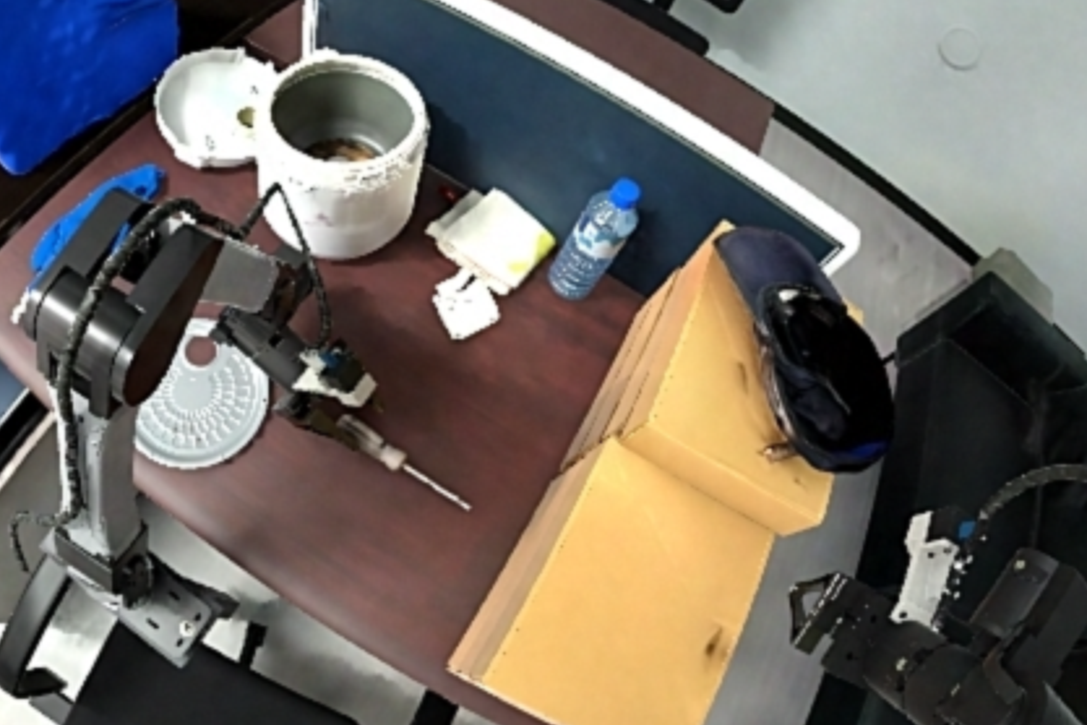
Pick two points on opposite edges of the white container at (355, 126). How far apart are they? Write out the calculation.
True size: about 19.7 cm
Edge pixels: (255, 138), (419, 173)
Size in pixels = sqrt((419 - 255)^2 + (173 - 138)^2) = 168 px
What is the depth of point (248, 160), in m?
0.893
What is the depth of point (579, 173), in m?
0.830
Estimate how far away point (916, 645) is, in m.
0.310
